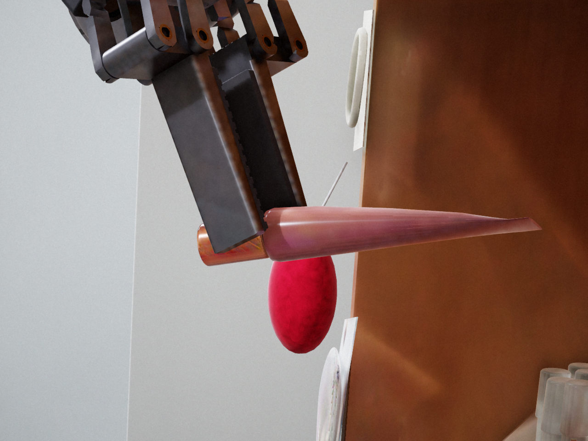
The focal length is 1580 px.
Prompt: How distant is the pink lip gloss tube at pixel (296, 229) from the spot at (321, 271)? I need it in millimeters. Reply in plain English.
Response: That's roughly 599 mm.

Prompt: How distant is the spot at (302, 52) from the spot at (390, 241)? I need it in millimeters. Reply in plain English.
Response: That's roughly 94 mm.

Prompt: How distant is the spot at (241, 59) from the spot at (243, 259)? I need it in millimeters. Reply in plain English.
Response: That's roughly 76 mm.

Prompt: How distant is the spot at (322, 330) from the spot at (482, 226)? I need it in millimeters. Reply in plain English.
Response: That's roughly 631 mm.

Prompt: Tell me how far into the scene the spot at (243, 259) sits, measured from the camera. I need it in millimeters. Reply in plain English.
Response: Somewhere near 567 mm.

